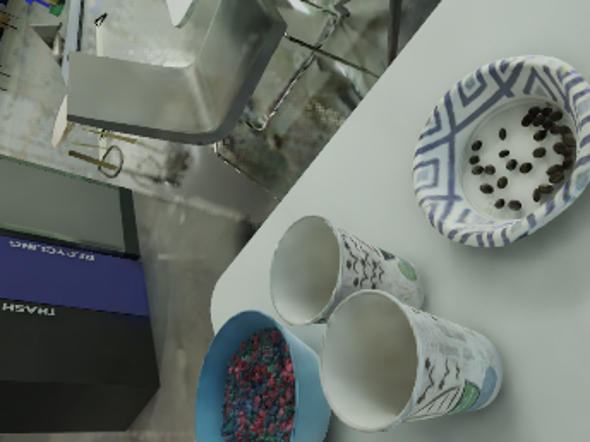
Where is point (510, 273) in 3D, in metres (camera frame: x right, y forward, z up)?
(0.164, 0.390, -0.040)

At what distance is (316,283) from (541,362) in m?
0.186

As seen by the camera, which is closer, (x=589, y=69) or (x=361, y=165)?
(x=589, y=69)

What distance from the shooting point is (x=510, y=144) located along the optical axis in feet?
1.354

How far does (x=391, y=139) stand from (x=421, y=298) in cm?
17.0

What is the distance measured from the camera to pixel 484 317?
399mm

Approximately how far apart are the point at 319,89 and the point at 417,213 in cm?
157.2

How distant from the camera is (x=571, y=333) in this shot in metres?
0.347

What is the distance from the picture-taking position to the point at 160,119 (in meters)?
1.590

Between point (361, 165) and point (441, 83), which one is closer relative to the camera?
point (441, 83)

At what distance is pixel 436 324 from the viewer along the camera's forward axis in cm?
33.9

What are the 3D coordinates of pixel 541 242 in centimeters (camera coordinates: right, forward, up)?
(18.1, 37.7, -1.6)

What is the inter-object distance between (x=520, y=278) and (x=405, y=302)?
92mm

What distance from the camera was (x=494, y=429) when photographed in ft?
1.224

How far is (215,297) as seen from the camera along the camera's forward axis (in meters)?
0.722

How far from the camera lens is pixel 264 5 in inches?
56.50

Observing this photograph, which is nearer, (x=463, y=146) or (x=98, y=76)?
(x=463, y=146)
